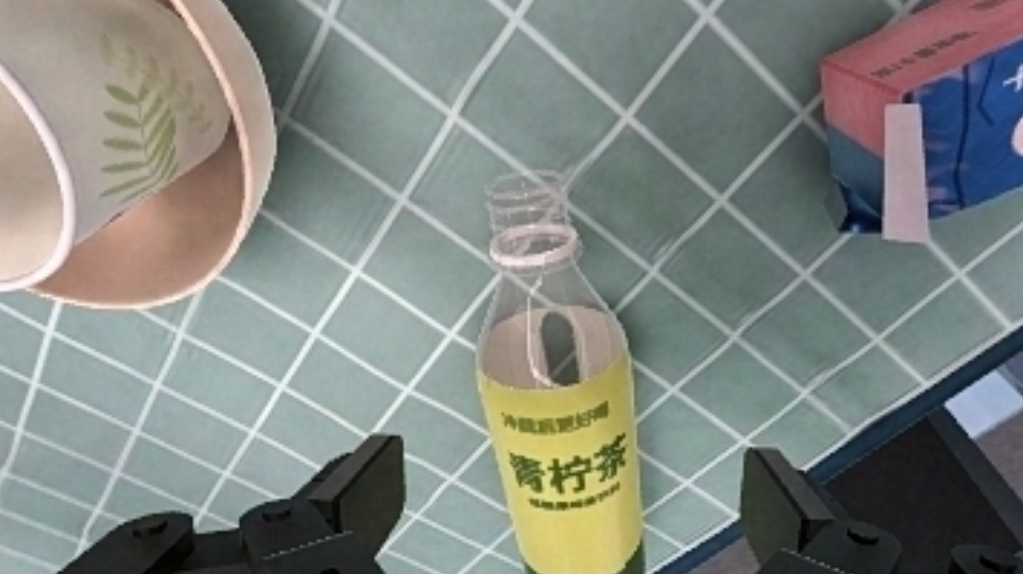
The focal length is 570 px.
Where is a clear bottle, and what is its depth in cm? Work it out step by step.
Pixel: (577, 529)
Endpoints: (478, 389), (630, 378)
Size in the image = sqrt((630 - 478)^2 + (389 - 378)^2) = 152 px
Actual size ≈ 5.6 cm
Distance = focal length * actual size / size in the image = 570 * 5.6 / 152 = 21.0 cm
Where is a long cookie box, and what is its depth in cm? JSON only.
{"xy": [966, 113], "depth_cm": 14.2}
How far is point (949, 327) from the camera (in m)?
0.241
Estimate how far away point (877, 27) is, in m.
0.182
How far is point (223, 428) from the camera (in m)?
0.287
